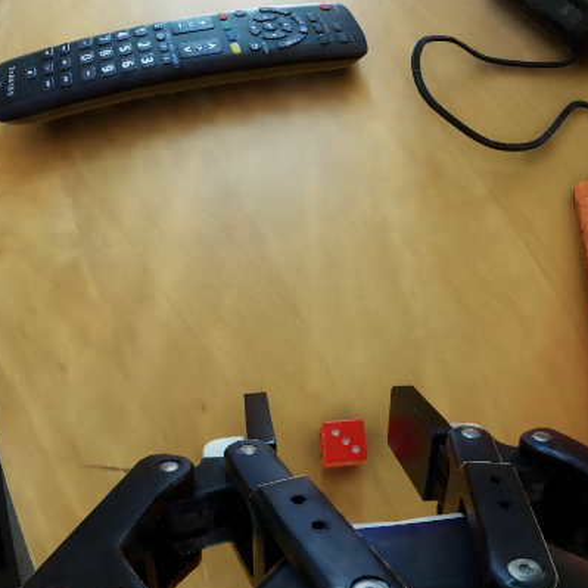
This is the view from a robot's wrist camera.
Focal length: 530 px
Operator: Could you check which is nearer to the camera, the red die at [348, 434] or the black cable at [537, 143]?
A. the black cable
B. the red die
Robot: B. the red die
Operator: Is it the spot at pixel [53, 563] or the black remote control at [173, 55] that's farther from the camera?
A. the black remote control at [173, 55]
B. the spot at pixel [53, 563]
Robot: A. the black remote control at [173, 55]
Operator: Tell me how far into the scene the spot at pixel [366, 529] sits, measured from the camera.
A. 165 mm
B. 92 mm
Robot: B. 92 mm
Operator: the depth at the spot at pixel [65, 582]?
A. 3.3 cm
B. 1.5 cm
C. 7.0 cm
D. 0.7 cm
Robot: C. 7.0 cm
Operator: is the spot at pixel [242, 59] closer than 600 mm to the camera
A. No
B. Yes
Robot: B. Yes
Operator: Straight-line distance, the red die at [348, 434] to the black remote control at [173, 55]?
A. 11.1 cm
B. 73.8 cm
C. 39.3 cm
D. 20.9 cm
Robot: D. 20.9 cm
